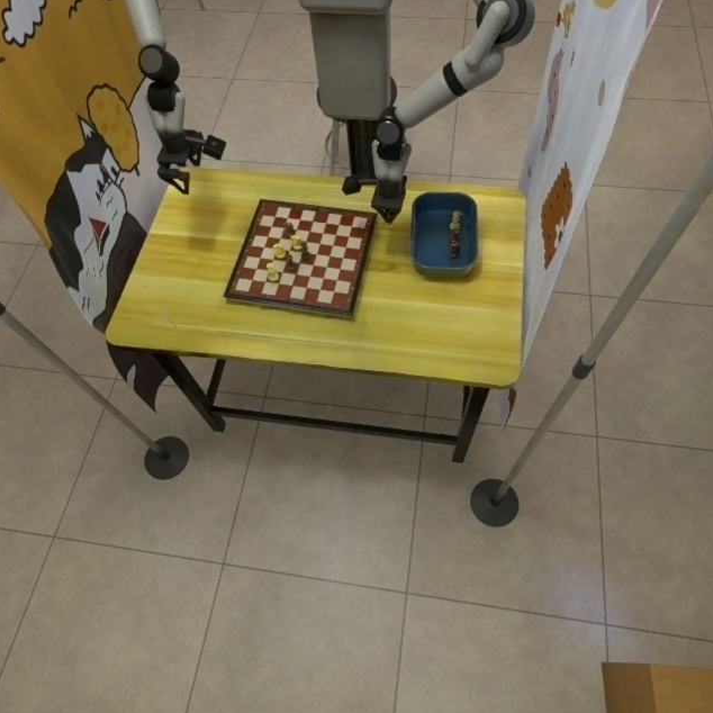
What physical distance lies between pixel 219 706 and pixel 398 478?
34.06 inches

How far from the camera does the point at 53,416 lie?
6.939ft

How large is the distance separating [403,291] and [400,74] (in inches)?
80.05

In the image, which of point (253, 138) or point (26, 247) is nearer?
point (26, 247)

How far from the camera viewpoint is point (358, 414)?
204.8 centimetres

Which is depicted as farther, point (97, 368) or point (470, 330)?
point (97, 368)

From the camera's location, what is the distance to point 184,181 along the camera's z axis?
1.24m

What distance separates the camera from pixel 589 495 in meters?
1.86

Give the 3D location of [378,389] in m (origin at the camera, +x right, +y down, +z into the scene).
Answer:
(0.082, 0.124, 2.090)

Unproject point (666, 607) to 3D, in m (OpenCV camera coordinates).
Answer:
(0.938, 0.760, 1.692)

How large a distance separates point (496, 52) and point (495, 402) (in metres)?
1.29

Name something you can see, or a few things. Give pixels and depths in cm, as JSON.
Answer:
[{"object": "blue plastic container", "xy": [423, 244], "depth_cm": 145.6}, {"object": "chessboard", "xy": [337, 260], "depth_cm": 141.9}]

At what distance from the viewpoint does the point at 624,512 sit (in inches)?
72.07

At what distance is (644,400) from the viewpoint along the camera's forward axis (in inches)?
79.06

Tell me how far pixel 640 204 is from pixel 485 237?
54.12 inches

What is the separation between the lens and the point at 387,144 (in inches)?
45.50

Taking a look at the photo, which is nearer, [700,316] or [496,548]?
[496,548]

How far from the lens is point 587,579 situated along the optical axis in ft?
5.71
